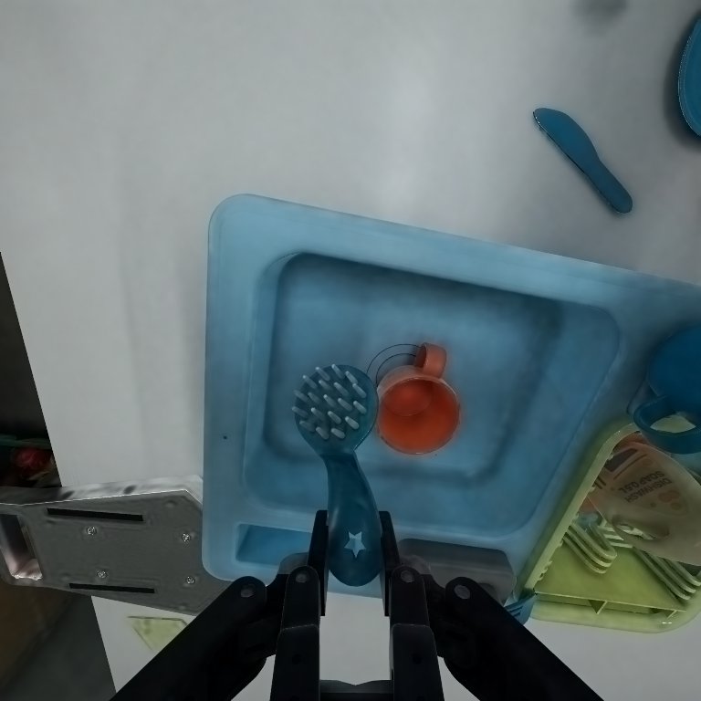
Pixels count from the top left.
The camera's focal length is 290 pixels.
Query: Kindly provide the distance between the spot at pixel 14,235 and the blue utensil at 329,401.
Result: ~29.9 centimetres
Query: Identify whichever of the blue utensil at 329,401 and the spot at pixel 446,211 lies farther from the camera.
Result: The spot at pixel 446,211
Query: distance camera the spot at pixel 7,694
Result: ~62.5 centimetres
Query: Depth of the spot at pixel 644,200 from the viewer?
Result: ~22.7 centimetres
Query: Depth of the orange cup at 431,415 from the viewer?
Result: ~22.7 centimetres
